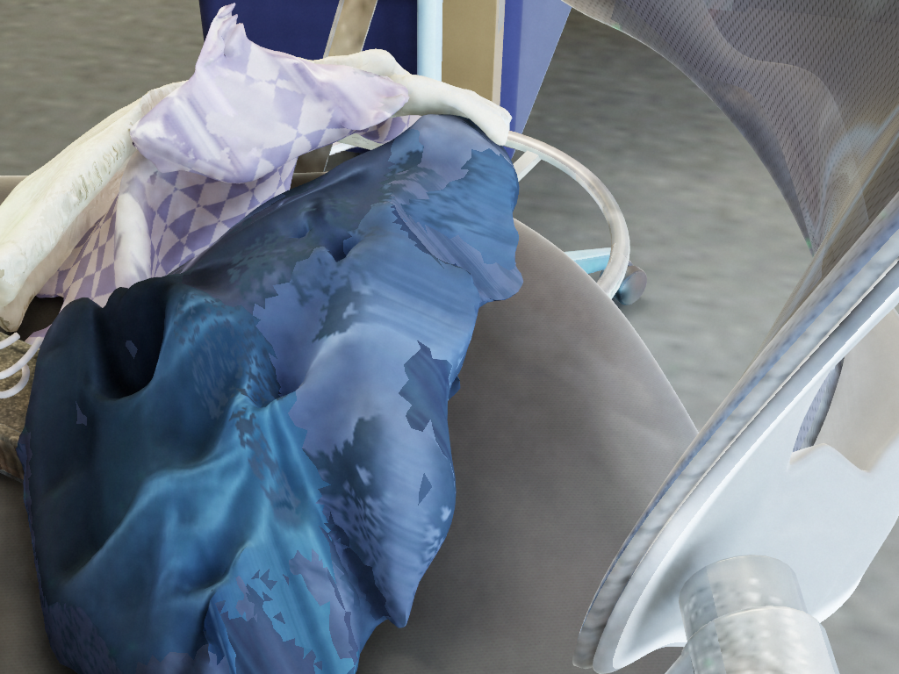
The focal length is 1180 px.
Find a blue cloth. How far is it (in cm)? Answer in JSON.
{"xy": [305, 420], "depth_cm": 43.4}
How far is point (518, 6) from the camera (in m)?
1.900
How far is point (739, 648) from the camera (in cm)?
18.7
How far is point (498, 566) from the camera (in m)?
0.488
